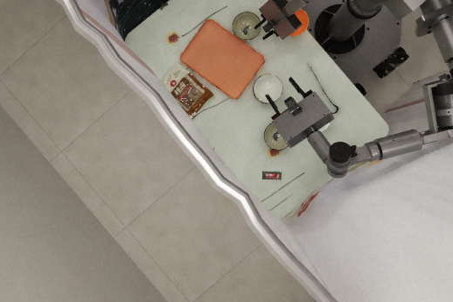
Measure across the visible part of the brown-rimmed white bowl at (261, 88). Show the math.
Physical span ≈ 11.5 cm
Edge pixels: (253, 88), (283, 88)
Span in pixels = 283 - 253 = 30 px
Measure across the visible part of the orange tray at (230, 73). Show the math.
Physical span ≈ 30.0 cm
Edge pixels: (192, 37), (251, 80)
Span in pixels = √((251 - 192)² + (80 - 37)²) = 73 px
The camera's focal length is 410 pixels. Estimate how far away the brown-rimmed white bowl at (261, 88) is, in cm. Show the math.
Distance from the camera = focal length × physical span / span in pixels = 410 × 11.5 / 30 = 157.2 cm
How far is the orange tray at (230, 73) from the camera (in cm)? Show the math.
Distance from the camera = focal length × physical span / span in pixels = 410 × 30.0 / 73 = 168.5 cm
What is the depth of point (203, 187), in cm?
245.3
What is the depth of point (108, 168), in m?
2.482
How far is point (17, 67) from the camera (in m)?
2.506
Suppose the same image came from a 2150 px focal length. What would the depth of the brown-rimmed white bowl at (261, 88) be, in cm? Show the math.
Distance from the camera = focal length × physical span / span in pixels = 2150 × 11.5 / 30 = 824.2 cm
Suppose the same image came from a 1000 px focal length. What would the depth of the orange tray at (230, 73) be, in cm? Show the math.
Distance from the camera = focal length × physical span / span in pixels = 1000 × 30.0 / 73 = 411.0 cm
